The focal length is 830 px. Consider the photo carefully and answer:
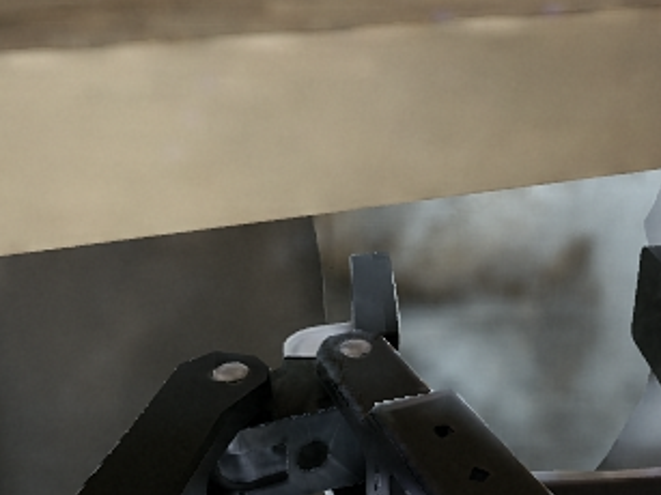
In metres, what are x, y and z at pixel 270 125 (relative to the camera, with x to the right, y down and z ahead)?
(-0.006, -0.011, 0.078)

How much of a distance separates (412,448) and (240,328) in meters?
0.102

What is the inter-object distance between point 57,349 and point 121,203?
0.374 ft

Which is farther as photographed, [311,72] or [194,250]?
[194,250]

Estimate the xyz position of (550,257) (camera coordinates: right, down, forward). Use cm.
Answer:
(4.8, 0.2, 18.0)

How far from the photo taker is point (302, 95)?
0.255ft

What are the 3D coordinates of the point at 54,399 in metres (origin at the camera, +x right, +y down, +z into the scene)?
(-0.061, 0.034, 0.185)

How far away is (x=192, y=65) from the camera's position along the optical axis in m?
0.074

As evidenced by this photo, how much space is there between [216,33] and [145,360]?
0.125 metres

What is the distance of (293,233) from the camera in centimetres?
18.5

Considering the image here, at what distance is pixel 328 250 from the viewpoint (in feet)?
0.588

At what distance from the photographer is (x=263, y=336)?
0.632 feet

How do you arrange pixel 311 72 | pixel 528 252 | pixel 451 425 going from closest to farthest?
pixel 311 72
pixel 451 425
pixel 528 252

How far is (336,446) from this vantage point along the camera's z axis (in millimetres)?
123

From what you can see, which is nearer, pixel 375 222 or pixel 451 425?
pixel 451 425

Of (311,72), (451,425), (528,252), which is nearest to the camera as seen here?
(311,72)

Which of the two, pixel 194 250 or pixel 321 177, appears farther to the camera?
pixel 194 250

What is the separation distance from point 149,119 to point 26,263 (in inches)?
4.26

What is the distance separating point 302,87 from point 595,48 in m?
0.030

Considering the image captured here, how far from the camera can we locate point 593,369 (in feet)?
0.666

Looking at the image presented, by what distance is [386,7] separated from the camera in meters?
0.087

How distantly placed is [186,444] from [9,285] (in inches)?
3.39

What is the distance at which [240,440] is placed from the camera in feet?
0.382
